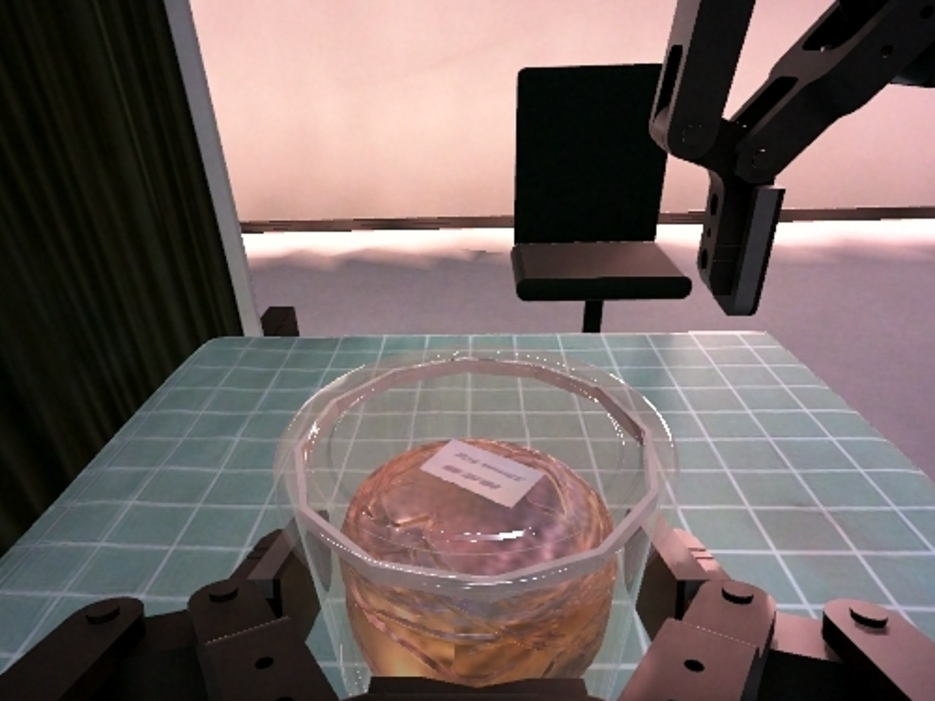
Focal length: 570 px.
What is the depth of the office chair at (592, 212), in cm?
148.2
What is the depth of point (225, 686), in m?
0.072
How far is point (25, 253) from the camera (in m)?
0.689
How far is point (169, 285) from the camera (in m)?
0.962
